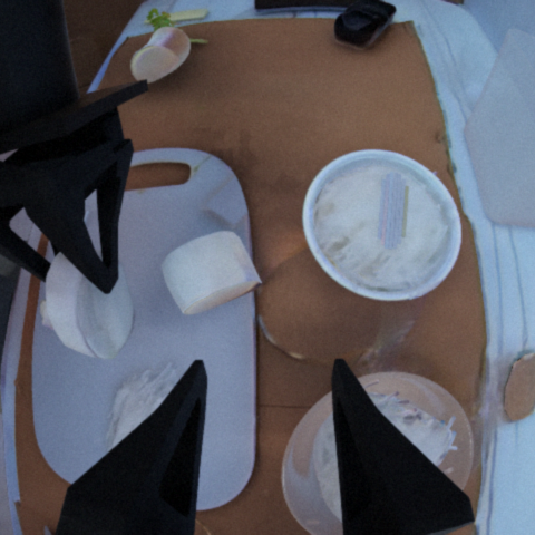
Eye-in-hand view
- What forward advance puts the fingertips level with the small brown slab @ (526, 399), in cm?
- 2.1 cm.
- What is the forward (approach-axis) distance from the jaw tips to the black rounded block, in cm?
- 35.0 cm.
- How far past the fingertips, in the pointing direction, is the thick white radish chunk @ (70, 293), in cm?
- 2.5 cm.
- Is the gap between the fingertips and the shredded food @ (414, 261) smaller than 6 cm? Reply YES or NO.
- NO.
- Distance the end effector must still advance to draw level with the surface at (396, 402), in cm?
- 1.4 cm.
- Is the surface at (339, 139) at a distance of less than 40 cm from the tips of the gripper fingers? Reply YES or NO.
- YES.
